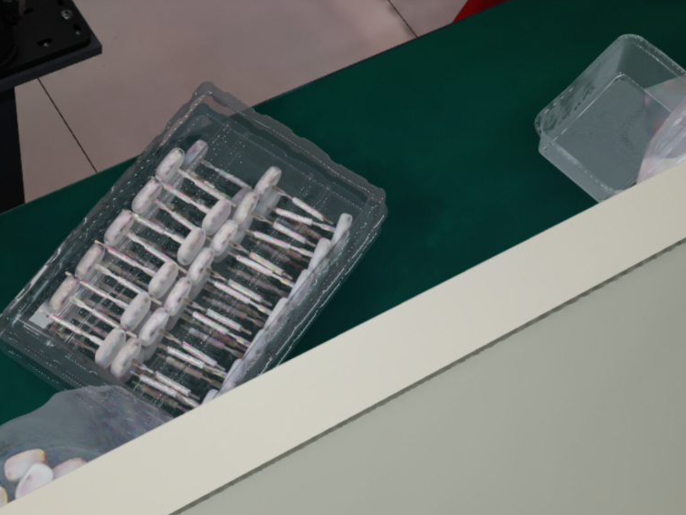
Question: Tell me how far into the scene pixel [357, 119] sits, measured from the camera. Answer in cm. Roughly is fine.
Answer: 132

Question: I need to know which is nearer the camera, pixel [10, 91] or pixel [635, 433].
Answer: pixel [635, 433]

Question: Who's closer to the camera, pixel [20, 34] or pixel [123, 370]?
Answer: pixel [123, 370]

Question: Depth estimate for pixel [197, 461], please. Answer in cm. Roughly is fine.
Answer: 64

Question: Could you estimate how far pixel [653, 390] is from the camera? Answer in cm. Roughly is fine.
Answer: 69

